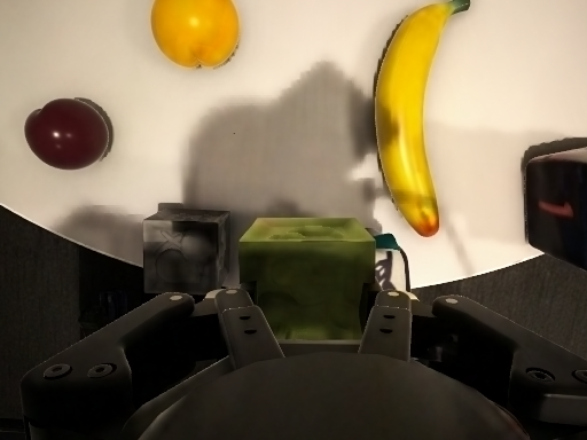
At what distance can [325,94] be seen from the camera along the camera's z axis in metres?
0.319

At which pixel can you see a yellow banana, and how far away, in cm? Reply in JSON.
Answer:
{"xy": [406, 164], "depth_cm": 29.4}

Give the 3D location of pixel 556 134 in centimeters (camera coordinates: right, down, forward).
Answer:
(21.4, -7.0, 32.5)

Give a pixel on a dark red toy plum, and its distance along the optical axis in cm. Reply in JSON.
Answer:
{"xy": [52, 136], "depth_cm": 27.4}

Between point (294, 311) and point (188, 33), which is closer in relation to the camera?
point (294, 311)

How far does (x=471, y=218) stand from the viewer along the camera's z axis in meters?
0.336

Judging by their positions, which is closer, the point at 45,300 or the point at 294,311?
the point at 294,311

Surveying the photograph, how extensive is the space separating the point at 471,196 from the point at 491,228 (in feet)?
0.108

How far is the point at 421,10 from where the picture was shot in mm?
285

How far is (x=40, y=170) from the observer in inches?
12.92

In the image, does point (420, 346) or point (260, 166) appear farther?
point (260, 166)

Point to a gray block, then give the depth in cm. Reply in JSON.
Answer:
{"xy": [202, 243], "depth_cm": 28.4}

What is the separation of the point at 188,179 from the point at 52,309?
3.395 ft

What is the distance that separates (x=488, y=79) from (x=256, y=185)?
205mm

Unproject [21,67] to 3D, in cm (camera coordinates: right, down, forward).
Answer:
(-21.5, -12.1, 31.5)

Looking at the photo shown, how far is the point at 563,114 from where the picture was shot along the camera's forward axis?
1.057ft

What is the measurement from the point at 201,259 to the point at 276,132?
0.119 meters

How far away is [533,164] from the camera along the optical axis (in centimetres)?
31.1

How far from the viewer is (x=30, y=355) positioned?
1150 millimetres

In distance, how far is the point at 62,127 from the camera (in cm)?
27.6
